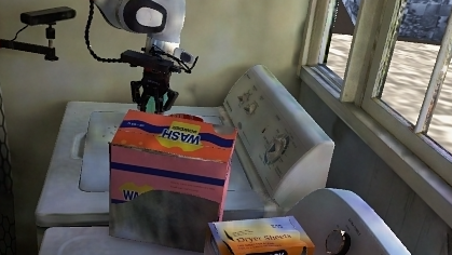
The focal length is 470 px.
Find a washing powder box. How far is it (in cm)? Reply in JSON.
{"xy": [170, 170], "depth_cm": 90.1}
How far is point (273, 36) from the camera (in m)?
1.75
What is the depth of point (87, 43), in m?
1.23
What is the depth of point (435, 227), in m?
1.05
